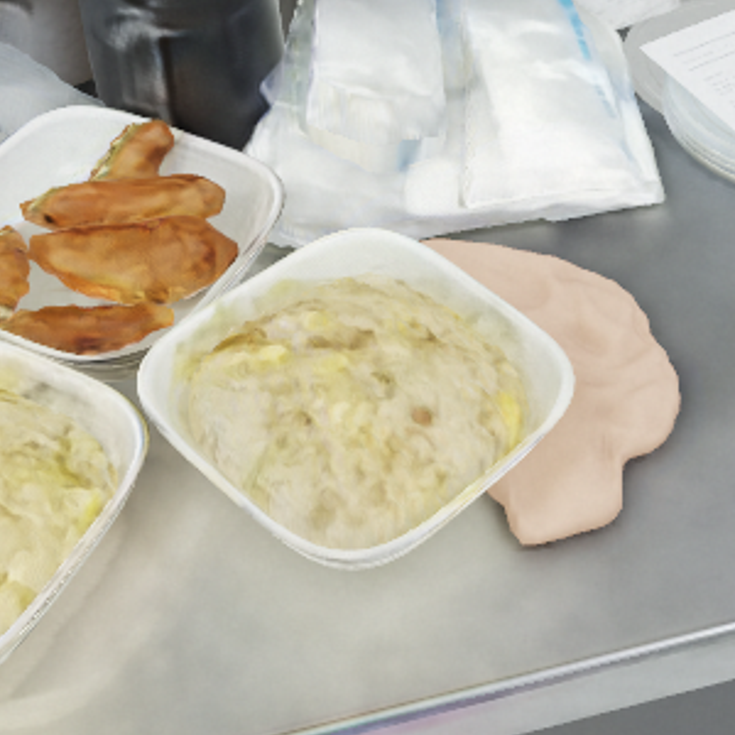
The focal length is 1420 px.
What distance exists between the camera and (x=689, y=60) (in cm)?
75.8

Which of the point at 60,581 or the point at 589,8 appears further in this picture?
the point at 589,8

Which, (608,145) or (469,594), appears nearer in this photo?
(469,594)

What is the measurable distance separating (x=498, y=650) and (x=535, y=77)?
1.026ft

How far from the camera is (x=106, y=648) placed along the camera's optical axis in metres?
0.565

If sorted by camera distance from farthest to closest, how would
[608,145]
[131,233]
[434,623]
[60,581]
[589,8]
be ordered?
[589,8], [608,145], [131,233], [434,623], [60,581]

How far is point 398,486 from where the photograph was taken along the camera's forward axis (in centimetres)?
55.2

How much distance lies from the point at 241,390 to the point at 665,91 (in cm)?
31.6

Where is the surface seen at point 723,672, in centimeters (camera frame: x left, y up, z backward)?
(-14.5, -12.3, -57.9)

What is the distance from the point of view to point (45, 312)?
24.95 inches

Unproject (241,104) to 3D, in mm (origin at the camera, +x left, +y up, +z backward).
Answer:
(62, 130, -699)

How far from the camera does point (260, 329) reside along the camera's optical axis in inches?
23.57

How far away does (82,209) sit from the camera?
0.653 metres

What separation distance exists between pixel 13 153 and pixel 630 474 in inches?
13.09

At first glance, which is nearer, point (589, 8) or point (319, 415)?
point (319, 415)

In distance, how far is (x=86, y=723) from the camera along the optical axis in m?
0.545

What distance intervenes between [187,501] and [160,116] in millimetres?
203

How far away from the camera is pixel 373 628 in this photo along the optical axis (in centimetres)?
56.5

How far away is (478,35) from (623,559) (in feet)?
0.976

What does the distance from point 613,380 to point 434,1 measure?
0.244 meters

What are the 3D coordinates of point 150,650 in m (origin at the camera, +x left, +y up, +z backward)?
(0.083, -0.108, -0.564)

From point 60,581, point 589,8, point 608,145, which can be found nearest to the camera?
point 60,581

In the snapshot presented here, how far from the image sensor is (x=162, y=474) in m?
0.619
